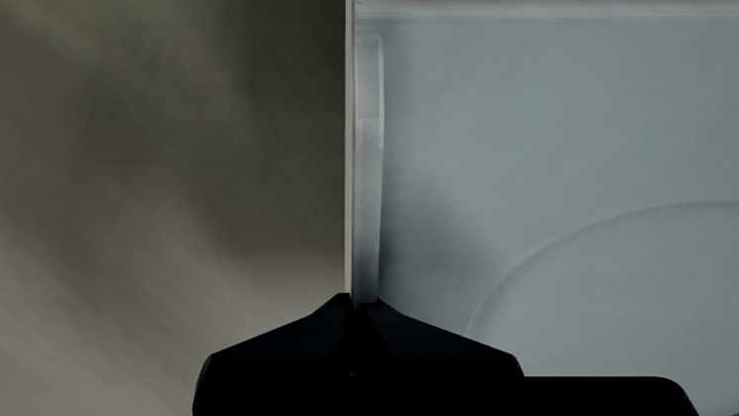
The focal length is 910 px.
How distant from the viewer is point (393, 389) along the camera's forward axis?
0.127 meters

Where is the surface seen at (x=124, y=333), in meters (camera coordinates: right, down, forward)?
(-0.104, 0.053, 0.381)

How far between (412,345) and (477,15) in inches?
2.28

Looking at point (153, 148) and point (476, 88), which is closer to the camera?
point (476, 88)

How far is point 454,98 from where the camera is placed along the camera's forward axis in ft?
0.555

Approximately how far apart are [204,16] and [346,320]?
0.141 metres

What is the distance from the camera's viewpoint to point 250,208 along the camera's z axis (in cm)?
33.3

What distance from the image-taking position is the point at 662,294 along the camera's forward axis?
0.702ft

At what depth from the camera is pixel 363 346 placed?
185 millimetres

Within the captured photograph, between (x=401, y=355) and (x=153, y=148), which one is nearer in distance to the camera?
(x=401, y=355)

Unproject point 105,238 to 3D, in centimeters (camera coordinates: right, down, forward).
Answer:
(-10.0, 1.2, 34.1)

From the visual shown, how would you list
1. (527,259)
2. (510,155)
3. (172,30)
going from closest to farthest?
(510,155), (527,259), (172,30)

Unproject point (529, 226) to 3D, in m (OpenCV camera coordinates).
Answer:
(0.034, 0.004, 0.194)

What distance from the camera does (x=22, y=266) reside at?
0.350m

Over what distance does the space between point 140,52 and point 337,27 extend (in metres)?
0.062

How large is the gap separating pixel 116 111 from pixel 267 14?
0.064 m

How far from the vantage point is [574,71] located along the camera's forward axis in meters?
0.166

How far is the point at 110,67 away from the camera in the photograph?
28.8cm

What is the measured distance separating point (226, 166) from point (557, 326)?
0.144 meters

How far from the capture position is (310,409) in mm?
124

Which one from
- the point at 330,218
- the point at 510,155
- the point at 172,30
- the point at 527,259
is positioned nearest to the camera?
the point at 510,155

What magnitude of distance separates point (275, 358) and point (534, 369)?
118 mm

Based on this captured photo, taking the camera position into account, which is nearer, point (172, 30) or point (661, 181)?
point (661, 181)
